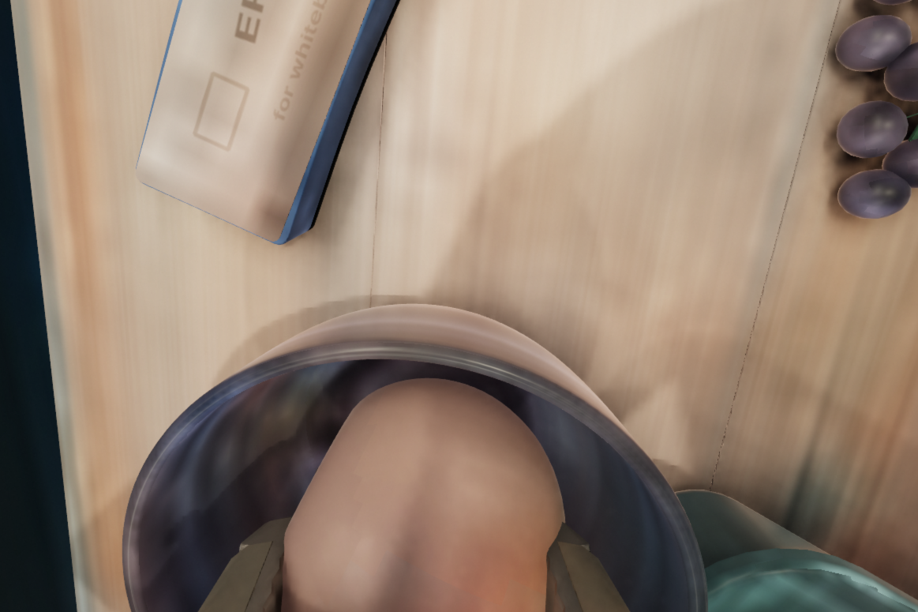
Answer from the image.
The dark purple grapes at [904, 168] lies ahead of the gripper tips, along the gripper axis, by 36 mm.
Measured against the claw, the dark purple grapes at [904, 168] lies right.
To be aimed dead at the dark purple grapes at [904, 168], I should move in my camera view up.
